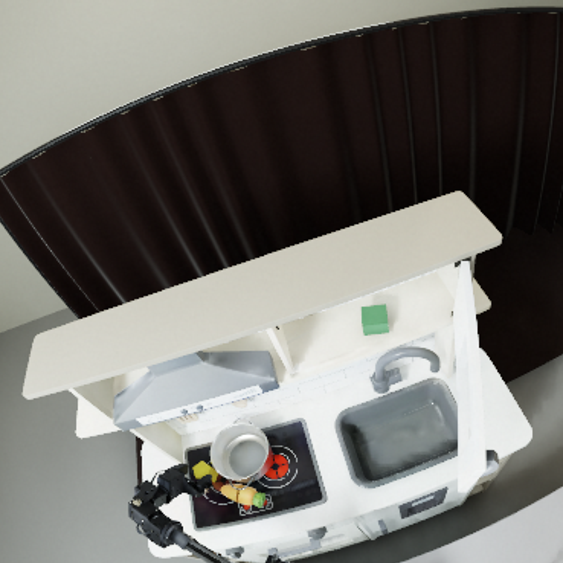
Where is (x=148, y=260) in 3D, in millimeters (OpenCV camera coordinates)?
(-482, -72, 1440)

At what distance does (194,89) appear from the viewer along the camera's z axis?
1047 millimetres

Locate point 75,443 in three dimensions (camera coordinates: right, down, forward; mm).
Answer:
(-906, 713, 1559)

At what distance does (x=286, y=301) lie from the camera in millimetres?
515

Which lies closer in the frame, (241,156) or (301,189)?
(241,156)

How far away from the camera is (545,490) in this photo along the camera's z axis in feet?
3.195

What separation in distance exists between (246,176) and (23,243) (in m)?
0.806

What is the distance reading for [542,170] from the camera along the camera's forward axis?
1.379m

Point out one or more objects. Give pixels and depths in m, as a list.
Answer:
- sink (427,411): 0.813 m
- silver metal pot (232,456): 0.798 m

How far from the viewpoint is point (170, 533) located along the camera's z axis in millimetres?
548

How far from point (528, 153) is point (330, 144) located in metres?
0.854

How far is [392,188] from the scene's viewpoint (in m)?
1.480

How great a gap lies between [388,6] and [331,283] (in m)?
1.478

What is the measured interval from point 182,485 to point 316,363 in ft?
1.178

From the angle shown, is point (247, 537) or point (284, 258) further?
point (247, 537)

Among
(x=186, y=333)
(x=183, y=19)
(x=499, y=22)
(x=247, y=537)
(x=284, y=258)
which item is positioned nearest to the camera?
(x=186, y=333)

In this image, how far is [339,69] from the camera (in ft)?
3.663

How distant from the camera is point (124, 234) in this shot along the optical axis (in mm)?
1364
